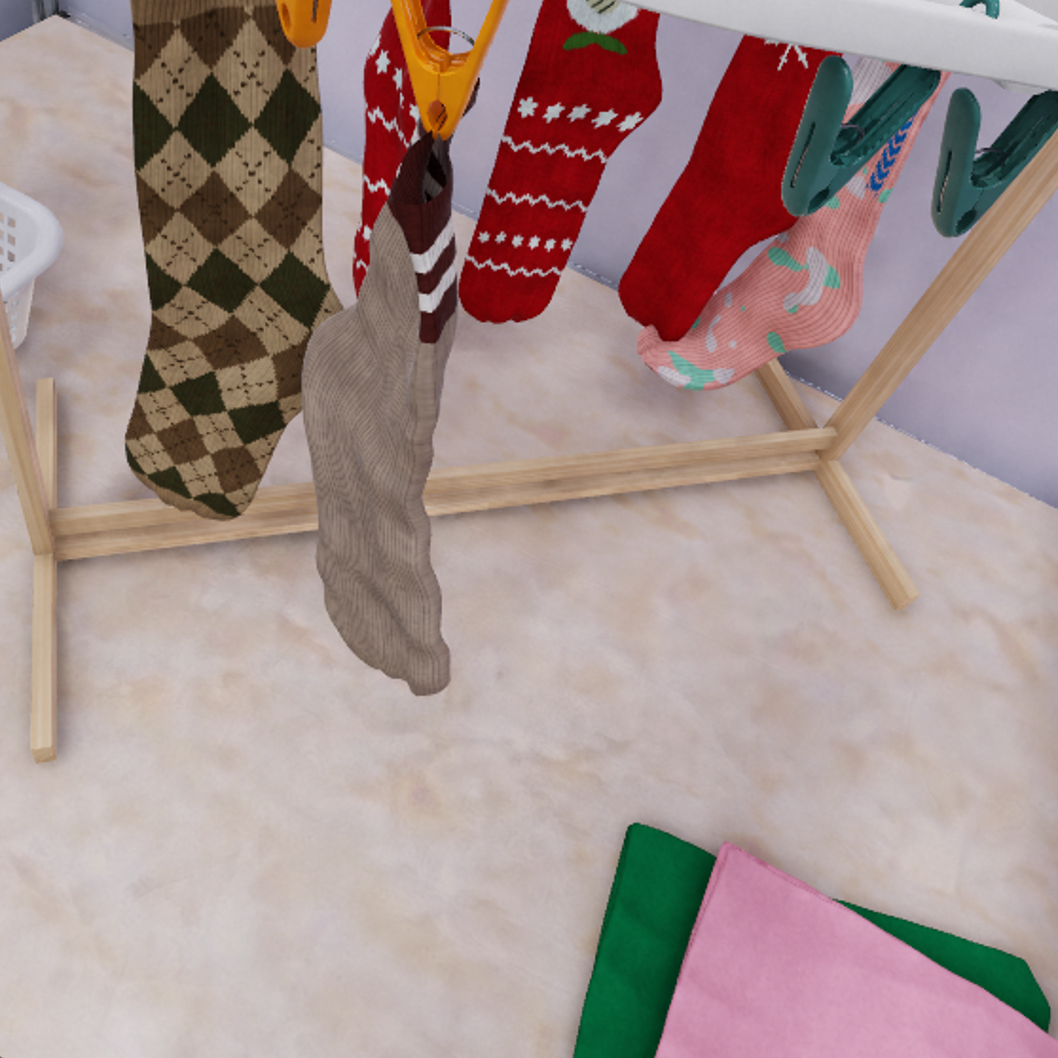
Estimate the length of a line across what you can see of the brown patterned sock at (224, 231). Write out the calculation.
Actual size ≈ 7.4 cm
Edge pixels: (142, 231), (322, 232)
Apparent size = √((322 - 142)² + (232 - 231)²) = 180 px
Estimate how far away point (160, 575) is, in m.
0.645
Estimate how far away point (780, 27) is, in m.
0.237
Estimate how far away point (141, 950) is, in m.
0.508
